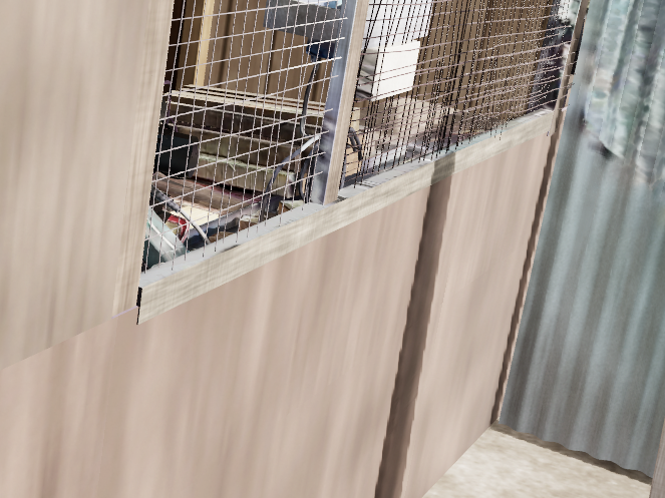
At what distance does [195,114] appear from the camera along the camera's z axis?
310.6cm

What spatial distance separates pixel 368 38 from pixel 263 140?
782 mm

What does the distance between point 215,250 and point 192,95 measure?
135.2cm

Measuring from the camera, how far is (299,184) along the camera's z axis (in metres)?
2.309

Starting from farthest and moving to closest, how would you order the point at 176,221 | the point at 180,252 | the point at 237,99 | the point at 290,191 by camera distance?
1. the point at 237,99
2. the point at 290,191
3. the point at 176,221
4. the point at 180,252

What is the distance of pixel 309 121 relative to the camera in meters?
3.001

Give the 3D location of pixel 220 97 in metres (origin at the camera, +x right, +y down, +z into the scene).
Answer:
(-0.261, -0.352, 3.194)

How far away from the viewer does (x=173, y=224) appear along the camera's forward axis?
261.4cm

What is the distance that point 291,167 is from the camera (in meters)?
2.944

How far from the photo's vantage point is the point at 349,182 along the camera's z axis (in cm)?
330.6

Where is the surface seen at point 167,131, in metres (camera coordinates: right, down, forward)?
(-0.293, -0.208, 2.435)

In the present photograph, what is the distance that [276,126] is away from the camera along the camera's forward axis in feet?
9.782

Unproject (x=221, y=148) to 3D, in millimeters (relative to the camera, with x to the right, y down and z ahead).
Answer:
(-247, -222, 3047)

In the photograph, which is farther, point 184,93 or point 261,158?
point 184,93

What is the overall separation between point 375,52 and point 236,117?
826mm

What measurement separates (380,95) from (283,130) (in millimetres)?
692

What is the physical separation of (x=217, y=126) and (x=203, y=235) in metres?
0.912

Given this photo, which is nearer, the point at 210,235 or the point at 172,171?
the point at 172,171

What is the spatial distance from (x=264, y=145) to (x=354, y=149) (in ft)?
2.085

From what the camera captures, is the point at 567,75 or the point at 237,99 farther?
the point at 567,75

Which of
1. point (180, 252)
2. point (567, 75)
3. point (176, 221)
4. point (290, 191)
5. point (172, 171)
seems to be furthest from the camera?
point (567, 75)

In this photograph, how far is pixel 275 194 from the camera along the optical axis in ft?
9.682

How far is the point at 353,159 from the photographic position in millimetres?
3216
